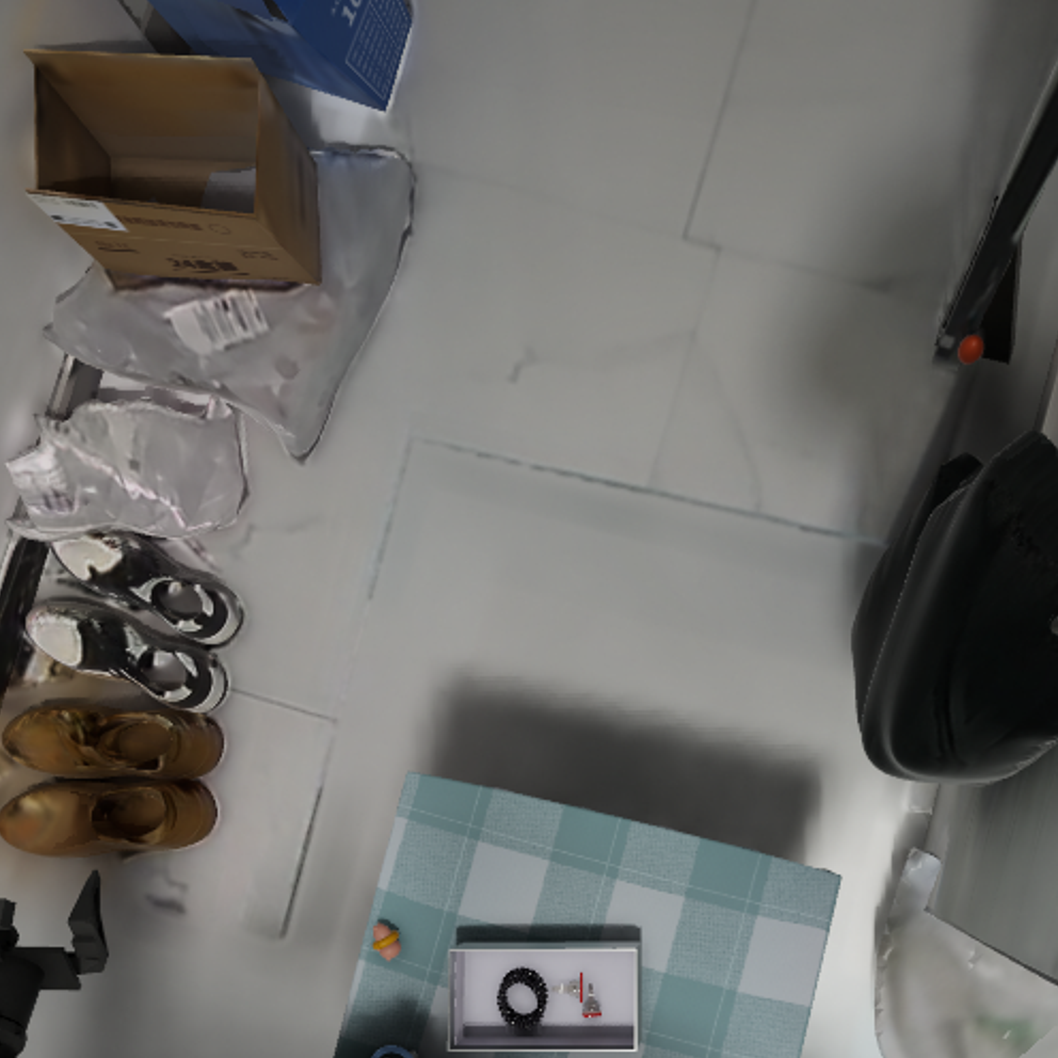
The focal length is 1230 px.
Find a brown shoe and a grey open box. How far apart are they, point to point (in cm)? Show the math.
Brown shoe: pixel (39, 730), depth ≈ 169.8 cm
Grey open box: pixel (489, 963), depth ≈ 127.3 cm
Gap across the image ≈ 72.5 cm
Depth gap = 169.8 - 127.3 = 42.5 cm
Distance = sqrt(gap across the image^2 + depth gap^2) = sqrt(72.5^2 + 42.5^2) = 84.0 cm
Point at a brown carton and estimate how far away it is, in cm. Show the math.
Pixel: (167, 114)
Opposite edges: (168, 276), (177, 55)
Size in the image = sqrt((177 - 168)^2 + (276 - 55)^2) = 221 px
Actual size ≈ 28.7 cm
Distance from the camera = focal length * actual size / size in the image = 1230 * 28.7 / 221 = 159.7 cm
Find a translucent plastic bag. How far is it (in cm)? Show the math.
Pixel: (120, 453)
Opposite edges: (121, 399), (125, 530)
Size in the image = sqrt((125 - 121)^2 + (530 - 399)^2) = 131 px
Actual size ≈ 17.9 cm
Distance from the camera = focal length * actual size / size in the image = 1230 * 17.9 / 131 = 168.1 cm
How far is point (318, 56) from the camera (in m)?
1.641
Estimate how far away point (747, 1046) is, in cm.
125.8
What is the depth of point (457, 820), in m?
1.291
